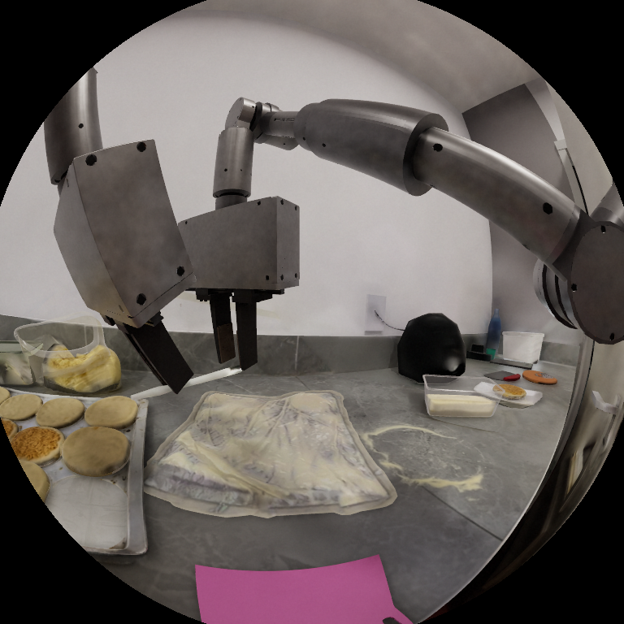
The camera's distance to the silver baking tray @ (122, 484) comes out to 13 centimeters.
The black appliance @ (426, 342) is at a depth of 62 centimeters.
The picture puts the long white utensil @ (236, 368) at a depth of 25 centimeters.
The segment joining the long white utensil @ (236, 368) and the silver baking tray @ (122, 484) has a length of 20 centimeters.
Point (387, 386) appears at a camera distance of 56 centimeters.
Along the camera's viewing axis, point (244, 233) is 19 centimeters out.
